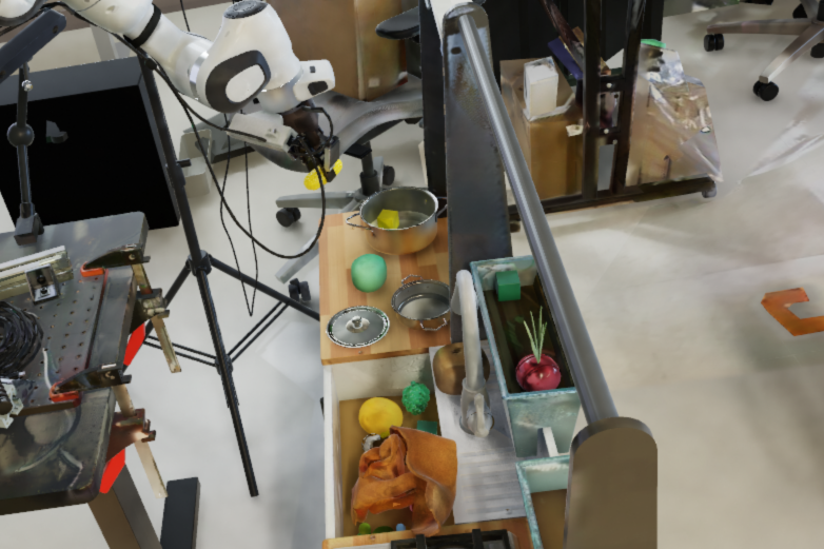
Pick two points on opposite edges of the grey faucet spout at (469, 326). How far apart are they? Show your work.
Real size: about 15.6 cm
Edges: (458, 271), (481, 387)
Size in the image = sqrt((481 - 458)^2 + (387 - 271)^2) = 118 px
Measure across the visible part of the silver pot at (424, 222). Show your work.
Real size: about 14.1 cm
Edges: (360, 205), (436, 232)
Size in the image = sqrt((436 - 360)^2 + (232 - 205)^2) = 81 px
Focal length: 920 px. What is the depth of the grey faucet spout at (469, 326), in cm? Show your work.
Distance from the camera = focal length * real size / size in the image = 920 * 15.6 / 118 = 121.6 cm
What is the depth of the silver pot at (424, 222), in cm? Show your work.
Distance from the camera = focal length * real size / size in the image = 920 * 14.1 / 81 = 160.1 cm
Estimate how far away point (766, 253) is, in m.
2.33
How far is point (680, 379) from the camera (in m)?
2.03
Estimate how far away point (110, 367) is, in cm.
118.5
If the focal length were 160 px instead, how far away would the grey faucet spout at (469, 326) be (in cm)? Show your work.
Distance from the camera = focal length * real size / size in the image = 160 * 15.6 / 118 = 21.2 cm
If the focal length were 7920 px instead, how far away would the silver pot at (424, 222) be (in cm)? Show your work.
Distance from the camera = focal length * real size / size in the image = 7920 * 14.1 / 81 = 1378.7 cm
